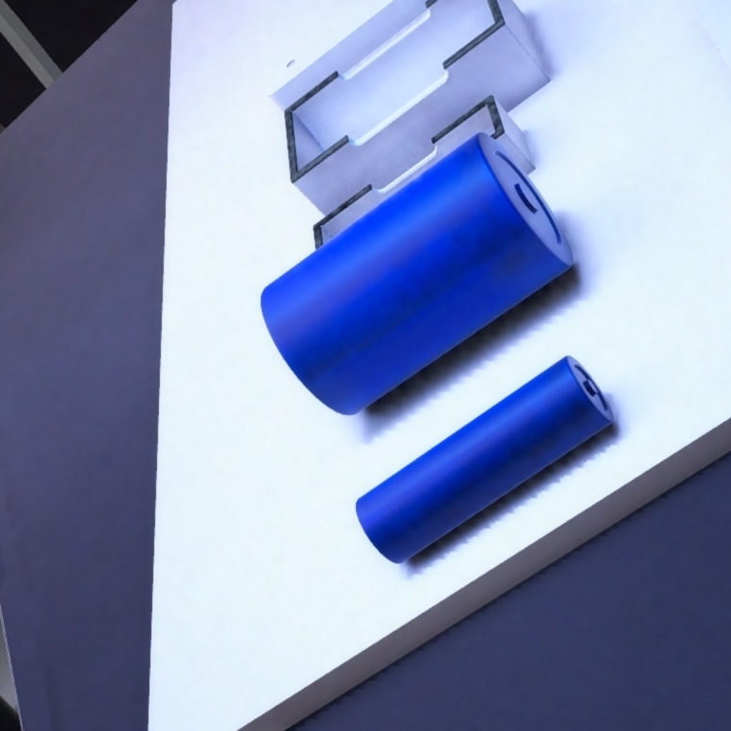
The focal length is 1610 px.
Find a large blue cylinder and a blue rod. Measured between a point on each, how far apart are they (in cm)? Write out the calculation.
Large blue cylinder: pixel (481, 267), depth ≈ 32.0 cm
Blue rod: pixel (536, 441), depth ≈ 29.0 cm
Difference in the image plane ≈ 3.4 cm
Depth difference = 32.0 - 29.0 = 3.0 cm
Straight-line distance = sqrt(difference in the image plane^2 + depth difference^2) = sqrt(3.4^2 + 3.0^2) = 4.5 cm
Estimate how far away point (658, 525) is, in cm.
28.0
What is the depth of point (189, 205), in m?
0.486
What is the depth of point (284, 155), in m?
0.465
